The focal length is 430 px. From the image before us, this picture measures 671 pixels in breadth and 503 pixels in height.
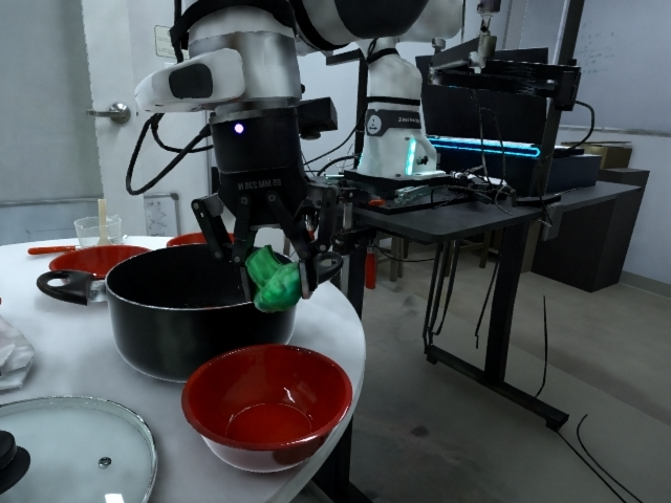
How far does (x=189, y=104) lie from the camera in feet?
1.04

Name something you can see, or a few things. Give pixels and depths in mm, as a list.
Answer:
- red bowl [310, 394]: 473 mm

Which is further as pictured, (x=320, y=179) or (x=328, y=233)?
(x=320, y=179)

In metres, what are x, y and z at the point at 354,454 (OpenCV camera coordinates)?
(0.063, 0.656, 1.383)

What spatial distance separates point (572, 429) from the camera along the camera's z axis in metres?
1.56

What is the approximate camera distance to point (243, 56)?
1.044 feet

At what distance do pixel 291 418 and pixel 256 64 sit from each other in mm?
345

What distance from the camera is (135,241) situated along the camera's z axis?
3.325ft

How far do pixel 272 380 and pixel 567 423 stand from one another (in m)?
1.52

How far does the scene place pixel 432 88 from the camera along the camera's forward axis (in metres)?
1.26

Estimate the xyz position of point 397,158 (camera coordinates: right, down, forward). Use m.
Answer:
(0.134, -0.199, 0.916)

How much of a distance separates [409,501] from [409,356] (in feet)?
2.57

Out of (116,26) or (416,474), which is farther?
(116,26)

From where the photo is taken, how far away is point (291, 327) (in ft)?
1.87

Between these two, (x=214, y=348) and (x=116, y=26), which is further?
(x=116, y=26)

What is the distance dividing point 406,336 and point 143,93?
196.8 centimetres

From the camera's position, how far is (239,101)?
336mm

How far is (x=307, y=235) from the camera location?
15.68 inches
